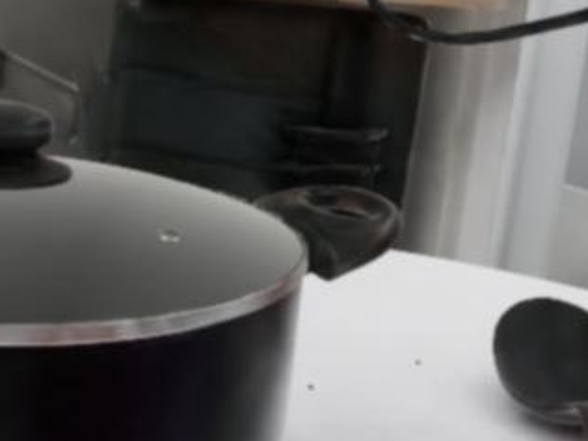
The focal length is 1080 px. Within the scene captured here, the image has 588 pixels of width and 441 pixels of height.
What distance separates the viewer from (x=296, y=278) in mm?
389

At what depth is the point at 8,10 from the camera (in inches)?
52.04

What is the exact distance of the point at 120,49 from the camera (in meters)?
1.011

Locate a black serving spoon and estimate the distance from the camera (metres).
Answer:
[547,382], 0.670 metres

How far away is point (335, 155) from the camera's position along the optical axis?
44.65 inches

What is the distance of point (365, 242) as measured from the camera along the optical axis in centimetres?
47.9

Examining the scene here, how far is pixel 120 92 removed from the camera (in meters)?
1.022

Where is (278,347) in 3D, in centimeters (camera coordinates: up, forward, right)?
(-4.3, 38.3, -0.7)

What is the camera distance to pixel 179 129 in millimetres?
1061

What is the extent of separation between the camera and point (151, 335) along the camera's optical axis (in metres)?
0.326
